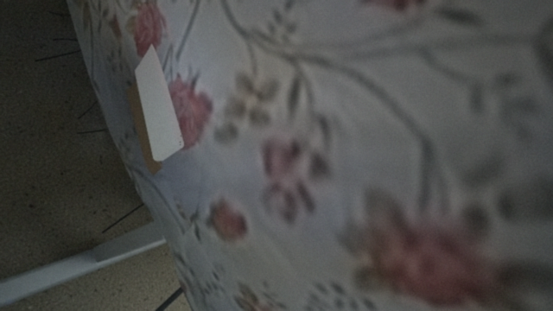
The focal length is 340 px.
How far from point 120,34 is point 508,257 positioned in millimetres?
353

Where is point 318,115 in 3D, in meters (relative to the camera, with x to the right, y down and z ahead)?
(0.027, -0.025, 0.214)

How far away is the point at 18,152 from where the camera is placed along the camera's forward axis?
40.60 inches

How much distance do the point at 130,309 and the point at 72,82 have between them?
0.822 metres

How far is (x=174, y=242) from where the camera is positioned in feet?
1.084

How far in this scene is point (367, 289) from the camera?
203 millimetres

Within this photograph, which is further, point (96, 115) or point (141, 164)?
point (96, 115)

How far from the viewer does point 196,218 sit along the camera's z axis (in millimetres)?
291

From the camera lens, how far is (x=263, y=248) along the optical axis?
0.799 ft

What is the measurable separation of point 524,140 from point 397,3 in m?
0.091

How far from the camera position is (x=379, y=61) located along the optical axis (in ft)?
0.617

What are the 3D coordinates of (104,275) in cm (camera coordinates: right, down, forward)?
(-55.4, 38.5, 108.7)

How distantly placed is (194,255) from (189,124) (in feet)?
0.398

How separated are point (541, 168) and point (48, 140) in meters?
1.286

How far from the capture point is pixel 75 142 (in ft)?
3.817

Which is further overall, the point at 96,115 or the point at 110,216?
the point at 96,115

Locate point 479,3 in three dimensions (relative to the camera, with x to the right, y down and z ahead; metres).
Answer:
(0.094, -0.070, 0.156)

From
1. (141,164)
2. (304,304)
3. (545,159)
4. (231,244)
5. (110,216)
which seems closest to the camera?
(545,159)

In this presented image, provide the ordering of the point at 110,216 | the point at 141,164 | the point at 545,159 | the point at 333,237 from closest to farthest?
the point at 545,159 < the point at 333,237 < the point at 141,164 < the point at 110,216

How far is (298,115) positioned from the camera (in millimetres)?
222

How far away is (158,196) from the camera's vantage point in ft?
1.074

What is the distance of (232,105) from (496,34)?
16.7 centimetres

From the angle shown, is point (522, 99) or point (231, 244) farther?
point (231, 244)
